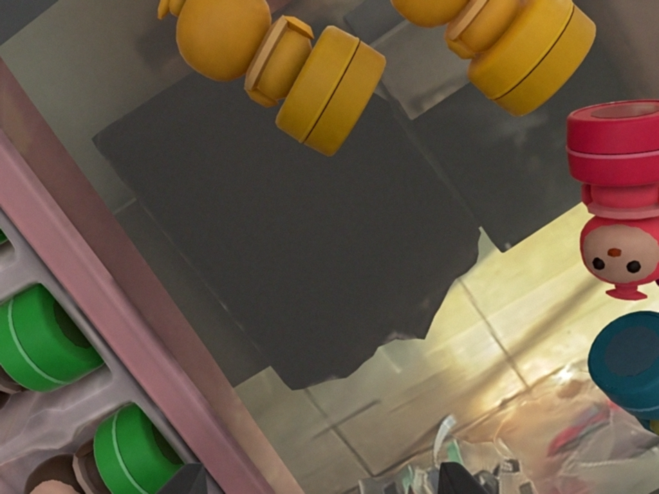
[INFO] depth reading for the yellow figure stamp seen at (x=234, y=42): 0.115 metres
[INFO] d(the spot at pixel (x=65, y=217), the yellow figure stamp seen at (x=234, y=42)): 0.045 metres
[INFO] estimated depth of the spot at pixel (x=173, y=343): 0.134 metres
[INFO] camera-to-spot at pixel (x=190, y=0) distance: 0.115 metres
